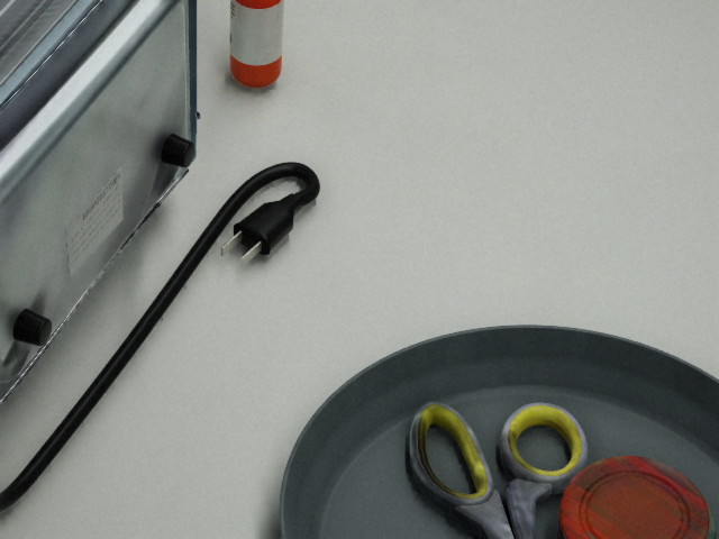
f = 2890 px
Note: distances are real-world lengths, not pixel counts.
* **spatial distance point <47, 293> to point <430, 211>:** 0.26 m
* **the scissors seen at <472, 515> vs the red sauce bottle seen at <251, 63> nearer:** The scissors
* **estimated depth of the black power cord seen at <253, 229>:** 1.48 m
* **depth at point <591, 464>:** 1.36 m
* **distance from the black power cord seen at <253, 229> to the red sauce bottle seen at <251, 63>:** 0.13 m
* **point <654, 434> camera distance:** 1.41 m
